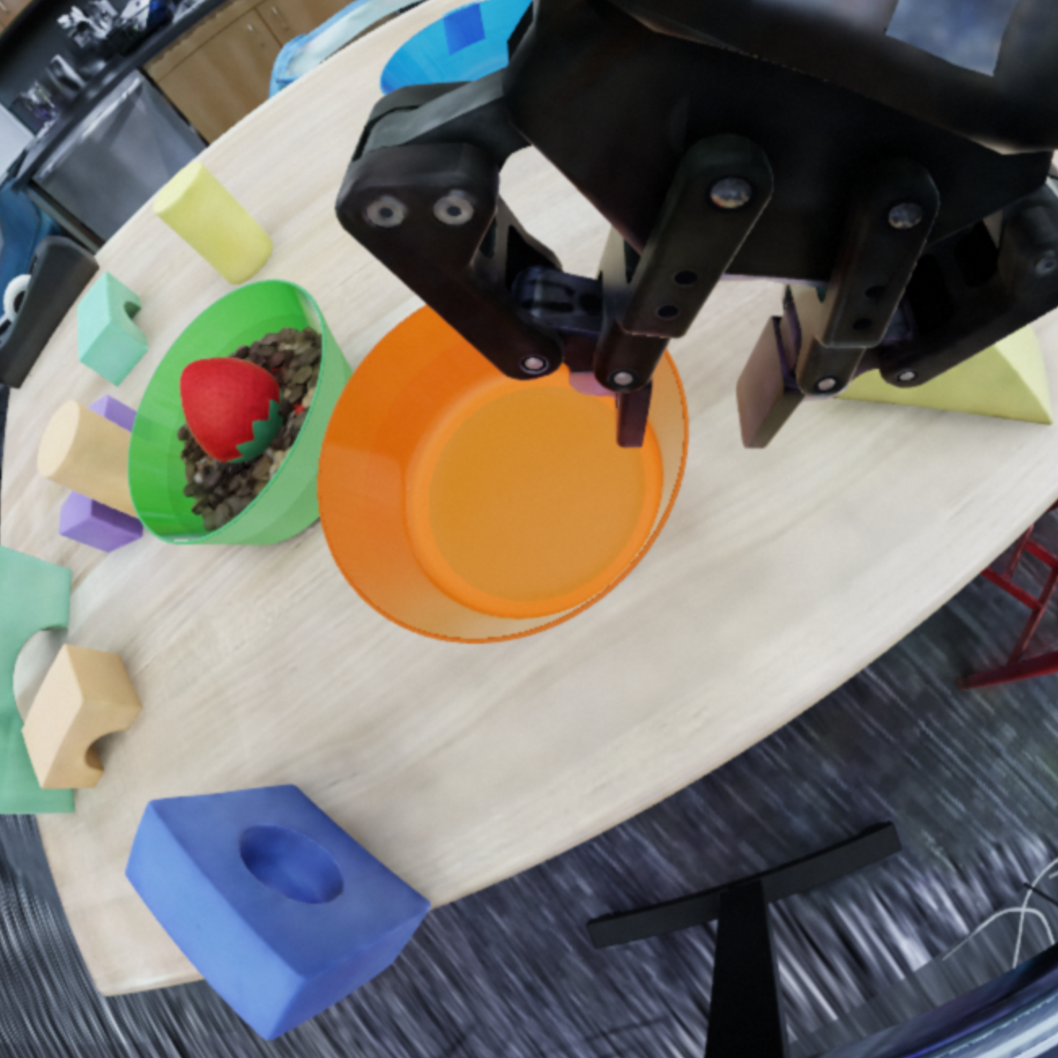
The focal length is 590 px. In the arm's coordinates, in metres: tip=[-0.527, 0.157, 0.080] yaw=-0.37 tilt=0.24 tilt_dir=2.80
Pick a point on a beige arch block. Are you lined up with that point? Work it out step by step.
Beige arch block: at (91, 701)
Spot straight below the gripper: (695, 466)
Error right in the image ~ -0.272 m
Error up in the image ~ -0.098 m
Image right, in the arm's axes = (cos(yaw), sin(yaw)) = (cos(-0.37), sin(-0.37)) = (0.932, -0.362)
Image up, in the arm's axes = (-sin(yaw), cos(yaw)) = (0.362, 0.932)
Move = error right * image right + error up * image up = -0.272 * (0.932, -0.362) + (-0.098) * (0.362, 0.932) = (-0.289, 0.007) m
New position = tip + move = (-0.527, 0.157) + (-0.289, 0.007) = (-0.816, 0.164) m
Length of the move = sqrt((-0.289)**2 + 0.007**2) = 0.289 m
Lined up (within 0.02 m)? 0.289 >= 0.02, so no
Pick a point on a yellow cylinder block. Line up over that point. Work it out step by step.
Yellow cylinder block: at (205, 223)
Spot straight below the gripper: (695, 466)
Error right in the image ~ -0.239 m
Error up in the image ~ 0.153 m
Image right, in the arm's axes = (cos(yaw), sin(yaw)) = (cos(-0.37), sin(-0.37)) = (0.932, -0.362)
Image up, in the arm's axes = (-sin(yaw), cos(yaw)) = (0.362, 0.932)
Move = error right * image right + error up * image up = -0.239 * (0.932, -0.362) + 0.153 * (0.362, 0.932) = (-0.167, 0.229) m
New position = tip + move = (-0.527, 0.157) + (-0.167, 0.229) = (-0.694, 0.386) m
Length of the move = sqrt((-0.167)**2 + 0.229**2) = 0.283 m
Lined up before moving (within 0.02 m)? 0.283 >= 0.02, so no
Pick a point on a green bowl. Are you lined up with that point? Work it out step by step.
Green bowl: at (151, 468)
Spot straight below the gripper: (695, 466)
Error right in the image ~ -0.236 m
Error up in the image ~ 0.011 m
Image right, in the arm's axes = (cos(yaw), sin(yaw)) = (cos(-0.37), sin(-0.37)) = (0.932, -0.362)
Image up, in the arm's axes = (-sin(yaw), cos(yaw)) = (0.362, 0.932)
Move = error right * image right + error up * image up = -0.236 * (0.932, -0.362) + 0.011 * (0.362, 0.932) = (-0.216, 0.096) m
New position = tip + move = (-0.527, 0.157) + (-0.216, 0.096) = (-0.743, 0.253) m
Length of the move = sqrt((-0.216)**2 + 0.096**2) = 0.236 m
Lined up (within 0.02 m)? 0.236 >= 0.02, so no
